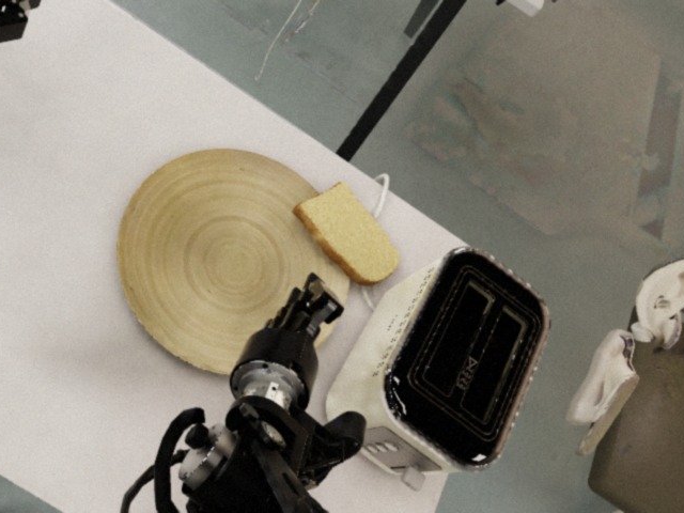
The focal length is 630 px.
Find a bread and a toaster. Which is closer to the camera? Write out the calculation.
Bread: pixel (328, 213), depth: about 83.0 cm
Toaster: pixel (448, 403), depth: about 64.8 cm
Compare the depths: 64.8 < 83.0
Closer to the camera: toaster
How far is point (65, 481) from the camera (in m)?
0.67
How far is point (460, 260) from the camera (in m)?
0.72
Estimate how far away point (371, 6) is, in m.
2.09
